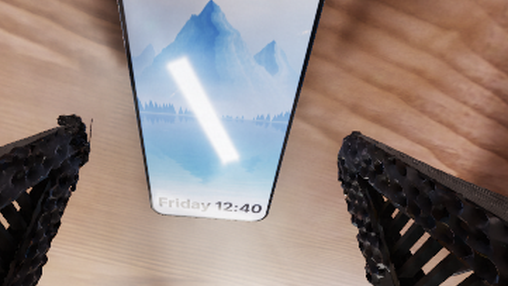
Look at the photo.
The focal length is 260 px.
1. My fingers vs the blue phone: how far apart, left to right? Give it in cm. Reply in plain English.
From here, 0.6 cm right.
